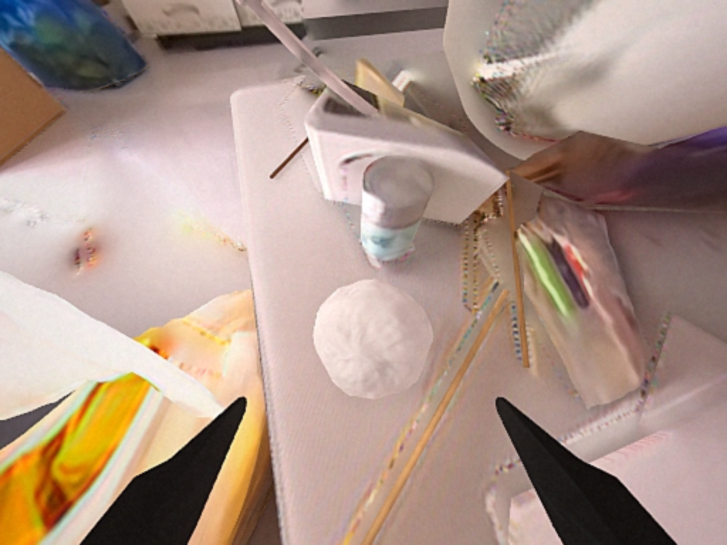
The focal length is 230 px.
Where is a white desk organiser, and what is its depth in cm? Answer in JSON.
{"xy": [355, 131], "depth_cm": 16.6}
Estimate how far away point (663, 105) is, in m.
0.140
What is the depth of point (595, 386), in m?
0.151
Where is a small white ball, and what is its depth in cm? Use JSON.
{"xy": [375, 354], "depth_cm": 10.8}
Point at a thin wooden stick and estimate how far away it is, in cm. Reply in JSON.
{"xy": [388, 500], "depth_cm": 13.0}
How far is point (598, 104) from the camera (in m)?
0.153
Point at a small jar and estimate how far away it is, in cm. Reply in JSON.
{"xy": [395, 178], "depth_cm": 14.9}
